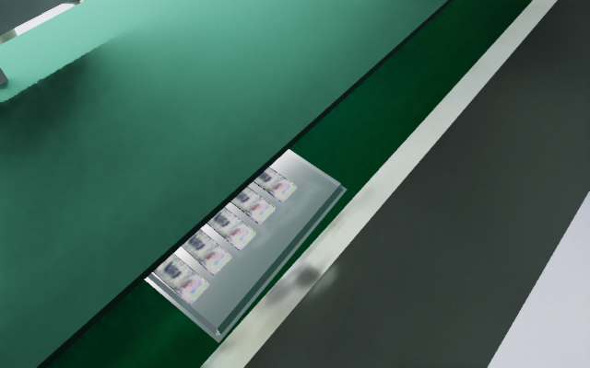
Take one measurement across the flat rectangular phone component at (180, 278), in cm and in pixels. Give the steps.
Physical size ~ 6.0 cm
Edge pixels: (172, 288), (191, 267)
Size in pixels = sqrt((191 - 172)**2 + (288 - 267)**2) = 28 px
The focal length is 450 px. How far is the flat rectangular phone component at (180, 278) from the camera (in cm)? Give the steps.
Distance = focal length * physical size / size in pixels = 450 * 6.0 / 28 = 96.4 cm
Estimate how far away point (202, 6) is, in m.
0.766
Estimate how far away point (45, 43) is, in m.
0.696
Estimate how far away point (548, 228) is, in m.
1.161
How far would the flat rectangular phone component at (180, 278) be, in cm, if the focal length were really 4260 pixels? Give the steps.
Distance = focal length * physical size / size in pixels = 4260 * 6.0 / 28 = 912.9 cm
